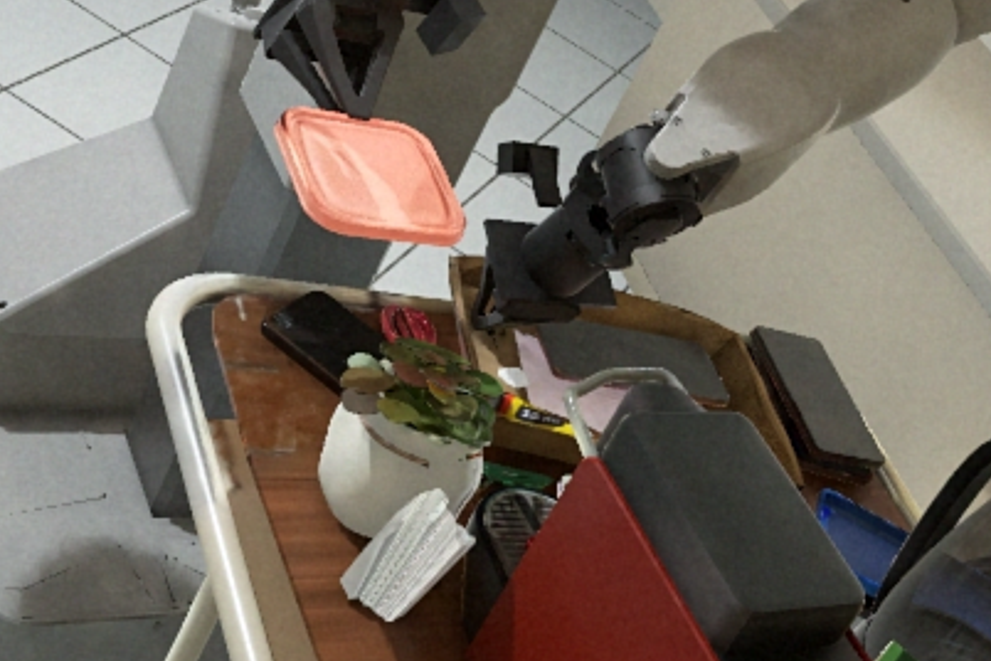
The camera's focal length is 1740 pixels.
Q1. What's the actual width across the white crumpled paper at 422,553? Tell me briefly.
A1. 4.6 centimeters

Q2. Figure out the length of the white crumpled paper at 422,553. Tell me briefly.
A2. Estimated 8.0 centimeters.

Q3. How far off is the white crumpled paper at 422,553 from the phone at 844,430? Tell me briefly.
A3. Somewhere around 48.4 centimeters.

